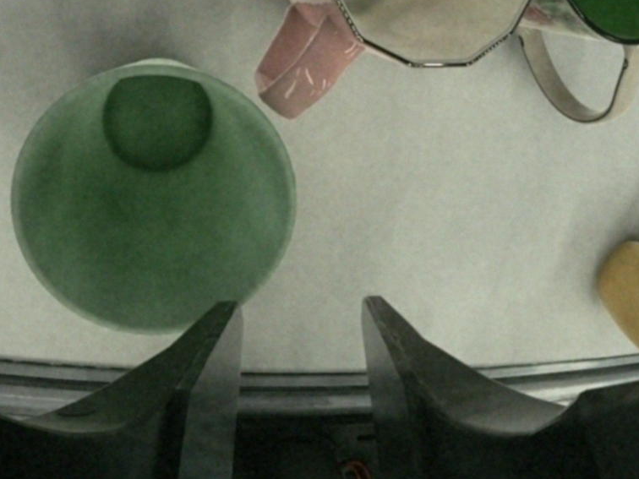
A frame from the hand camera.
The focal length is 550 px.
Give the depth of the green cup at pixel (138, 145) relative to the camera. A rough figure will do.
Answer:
The depth is 27 cm.
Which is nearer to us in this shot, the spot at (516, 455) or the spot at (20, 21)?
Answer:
The nearer one is the spot at (516, 455).
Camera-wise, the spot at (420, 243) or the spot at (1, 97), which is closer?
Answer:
Pretty sure it's the spot at (1, 97).
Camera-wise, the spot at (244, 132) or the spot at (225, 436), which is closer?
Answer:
Closer: the spot at (225, 436)
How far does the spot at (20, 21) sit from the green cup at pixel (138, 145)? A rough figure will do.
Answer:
Around 9 cm, point to point.
